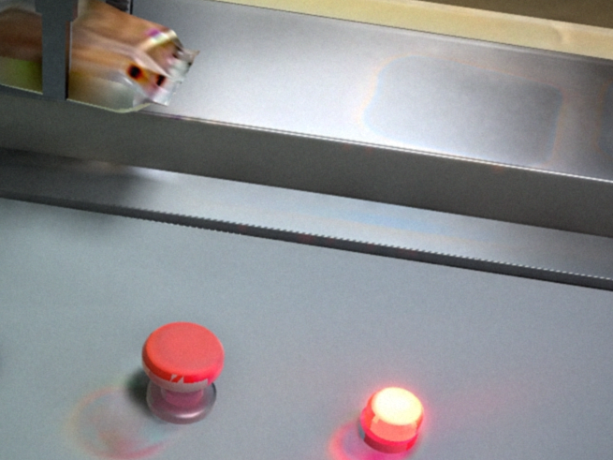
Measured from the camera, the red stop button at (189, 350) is 674 millimetres away.
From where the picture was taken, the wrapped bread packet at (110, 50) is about 716 millimetres away.
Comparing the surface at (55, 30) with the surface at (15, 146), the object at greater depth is the surface at (15, 146).
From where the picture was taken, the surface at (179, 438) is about 677 millimetres away.
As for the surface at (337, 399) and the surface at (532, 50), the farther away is the surface at (532, 50).
